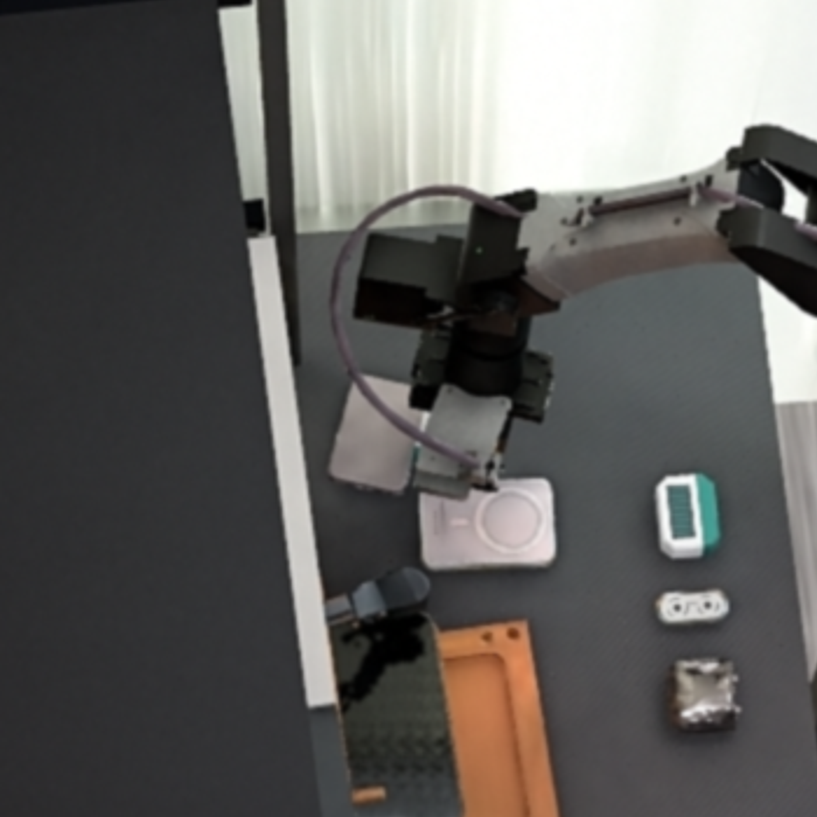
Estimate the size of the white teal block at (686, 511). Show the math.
Physical size ≈ 6.2 cm
Edges: (684, 476), (690, 557)
Size in the image = √((690 − 684)² + (557 − 476)²) = 81 px
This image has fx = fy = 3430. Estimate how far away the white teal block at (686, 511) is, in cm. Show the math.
Depth = focal length × physical size / size in the image = 3430 × 6.2 / 81 = 262.5 cm
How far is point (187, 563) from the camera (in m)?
1.953
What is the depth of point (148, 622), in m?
1.936
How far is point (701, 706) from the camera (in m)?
2.509
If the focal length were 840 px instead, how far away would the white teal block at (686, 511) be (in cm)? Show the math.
Depth = focal length × physical size / size in the image = 840 × 6.2 / 81 = 64.3 cm
